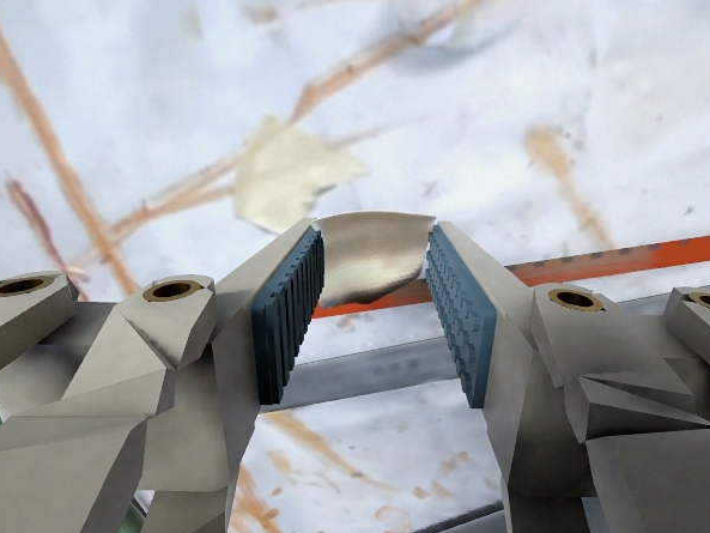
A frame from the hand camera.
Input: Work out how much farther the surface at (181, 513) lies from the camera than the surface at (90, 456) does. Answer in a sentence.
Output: With the surface at (90, 456) set to zero depth, the surface at (181, 513) sits at 2.4 centimeters.
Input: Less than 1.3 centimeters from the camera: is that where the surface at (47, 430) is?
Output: no
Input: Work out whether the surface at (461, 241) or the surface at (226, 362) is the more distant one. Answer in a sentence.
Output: Of the pair the surface at (461, 241) and the surface at (226, 362), the one farther out is the surface at (461, 241).
